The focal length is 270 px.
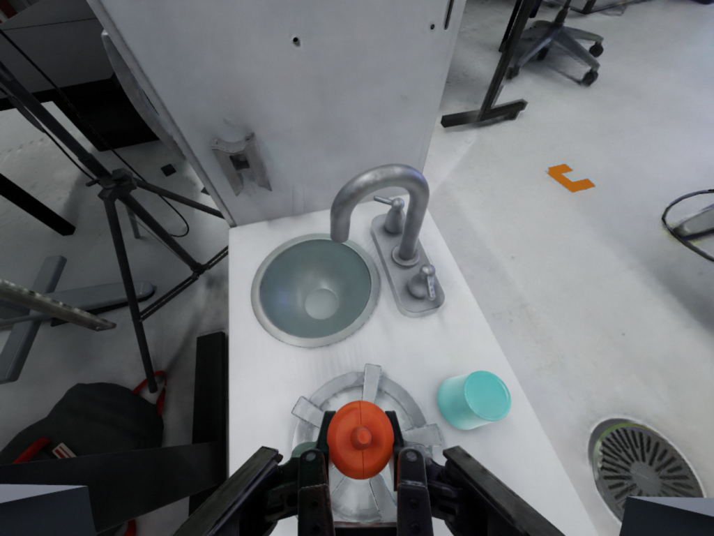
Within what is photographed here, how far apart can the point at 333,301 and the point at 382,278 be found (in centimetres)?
9.2

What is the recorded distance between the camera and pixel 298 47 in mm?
240

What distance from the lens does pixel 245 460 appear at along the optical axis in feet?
0.830

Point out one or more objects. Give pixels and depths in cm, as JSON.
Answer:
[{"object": "grey panel", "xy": [125, 64], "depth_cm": 24.3}, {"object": "teal cup", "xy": [476, 395], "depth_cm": 22.0}, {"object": "furniture", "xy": [510, 75], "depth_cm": 150.8}, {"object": "tap spout", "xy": [365, 181], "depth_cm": 21.8}, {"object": "faucet handle", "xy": [391, 227], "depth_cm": 36.2}, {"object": "gray sink bowl", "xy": [329, 280], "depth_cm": 41.6}]

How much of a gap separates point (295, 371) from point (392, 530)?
216 mm

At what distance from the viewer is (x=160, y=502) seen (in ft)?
1.341

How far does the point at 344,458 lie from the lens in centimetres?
12.9

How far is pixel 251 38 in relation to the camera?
0.743ft

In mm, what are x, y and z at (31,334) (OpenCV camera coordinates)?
(-924, 189, 760)

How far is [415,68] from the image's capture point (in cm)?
27.8

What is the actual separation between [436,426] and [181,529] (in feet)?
0.693

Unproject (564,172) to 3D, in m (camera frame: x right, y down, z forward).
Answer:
(0.877, -0.406, 1.134)

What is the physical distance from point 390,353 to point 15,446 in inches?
34.86

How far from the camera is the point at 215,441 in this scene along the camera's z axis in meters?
0.609

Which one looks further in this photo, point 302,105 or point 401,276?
point 401,276

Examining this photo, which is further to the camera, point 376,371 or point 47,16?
point 47,16

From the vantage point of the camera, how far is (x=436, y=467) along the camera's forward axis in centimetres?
12.6
